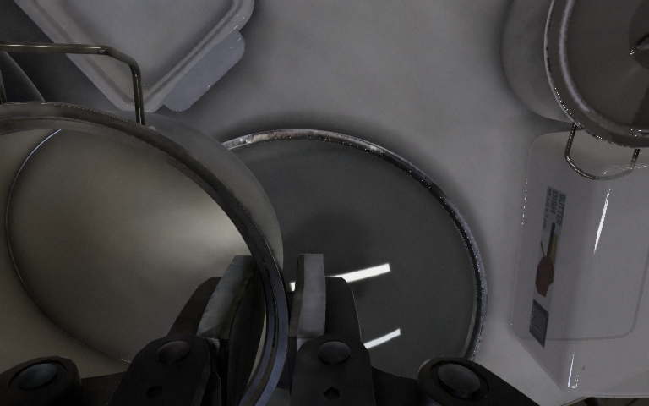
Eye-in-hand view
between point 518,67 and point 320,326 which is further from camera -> Point 518,67.
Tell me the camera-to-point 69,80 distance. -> About 253mm.
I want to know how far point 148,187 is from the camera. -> 130mm, roughly.
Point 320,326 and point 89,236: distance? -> Roughly 93mm in a straight line.
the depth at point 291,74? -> Maybe 250mm.
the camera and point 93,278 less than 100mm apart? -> Nope.
